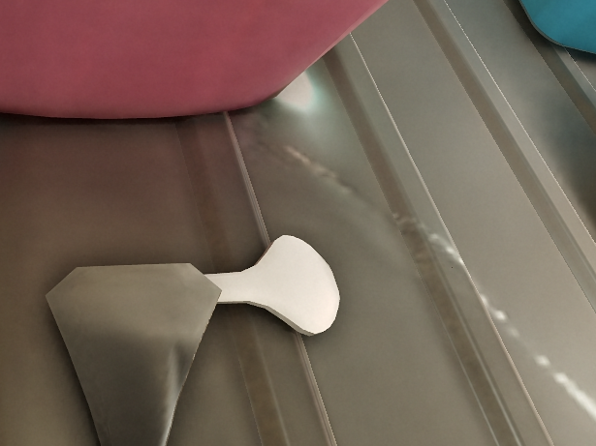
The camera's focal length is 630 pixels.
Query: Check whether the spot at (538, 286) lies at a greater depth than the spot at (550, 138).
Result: nope
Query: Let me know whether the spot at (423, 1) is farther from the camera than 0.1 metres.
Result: yep
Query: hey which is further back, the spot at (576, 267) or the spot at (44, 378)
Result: spot at (576, 267)
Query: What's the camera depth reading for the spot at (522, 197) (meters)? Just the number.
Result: 0.192
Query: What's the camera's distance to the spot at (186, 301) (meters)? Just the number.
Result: 0.098
